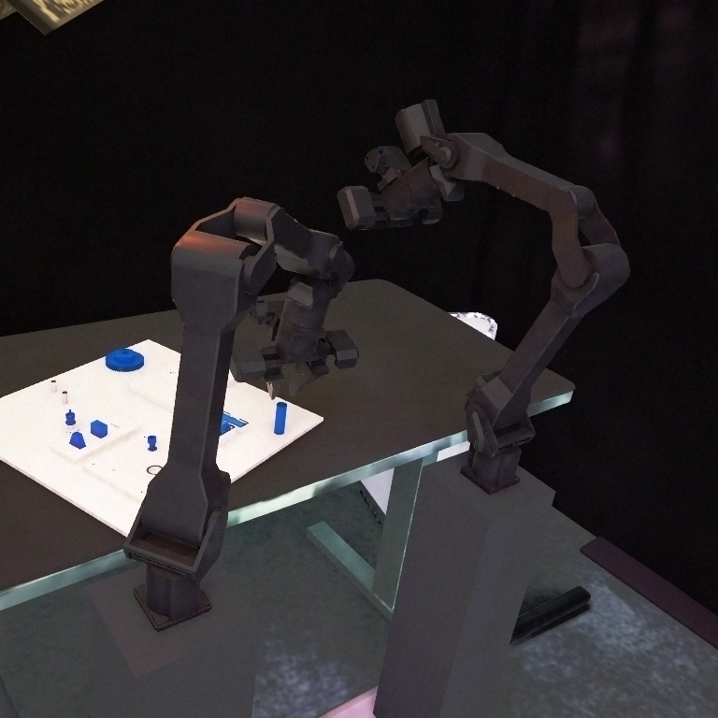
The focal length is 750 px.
**Question:** Work out how far the blue round toothed disc located at (x=112, y=363) is from the camera's viewpoint. Use centimeters. Leave out the unit.
**Answer:** 122.7

**Question:** Work out how far the spot at pixel (x=677, y=668) is from the camera's viewpoint. Use centimeters. Leave out the unit.
**Answer:** 183.6

**Question:** Work out how far the spot at pixel (x=232, y=625) is from the camera's viewpoint. Use centimeters. Leave out the unit.
**Answer:** 79.2

**Question:** Work out how far the spot at pixel (x=487, y=506) is from the camera's viewpoint. Use centimeters. Leave out the unit.
**Answer:** 104.1

**Question:** Work out how far the spot at pixel (x=177, y=325) is from the camera's viewpoint. Use centimeters. Leave out the unit.
**Answer:** 142.4

**Question:** Work out how far the spot at pixel (x=460, y=576) is from the camera's viewpoint. Use centimeters. Leave out the unit.
**Answer:** 108.4

**Question:** Which has the larger depth value, the spot at pixel (x=357, y=462) or the spot at pixel (x=26, y=599)?
**Answer:** spot at pixel (x=357, y=462)

